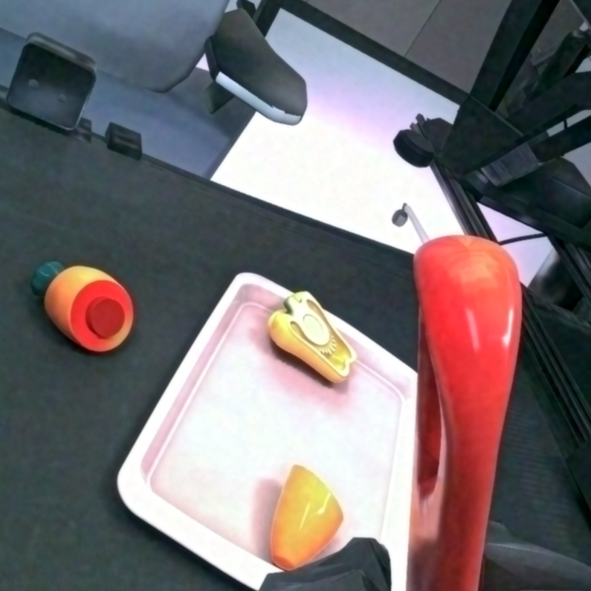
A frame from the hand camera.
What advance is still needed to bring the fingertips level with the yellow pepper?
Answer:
around 0.367 meters
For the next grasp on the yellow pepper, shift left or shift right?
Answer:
left
